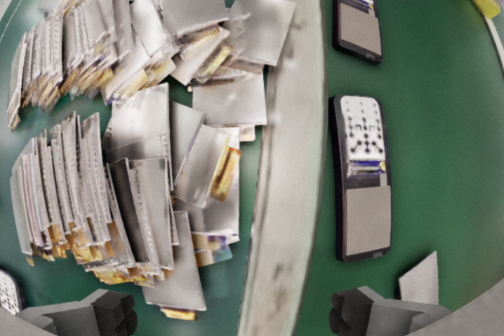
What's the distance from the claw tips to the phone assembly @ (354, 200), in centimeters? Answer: 12.1 centimeters.
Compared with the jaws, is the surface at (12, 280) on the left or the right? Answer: Left.
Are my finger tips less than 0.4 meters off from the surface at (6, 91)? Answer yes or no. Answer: Yes.
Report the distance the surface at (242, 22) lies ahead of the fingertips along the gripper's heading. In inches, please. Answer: 2.5 inches.
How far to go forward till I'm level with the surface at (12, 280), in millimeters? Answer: 63 millimeters.
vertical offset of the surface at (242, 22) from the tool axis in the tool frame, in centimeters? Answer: Up: 17.6 centimeters.
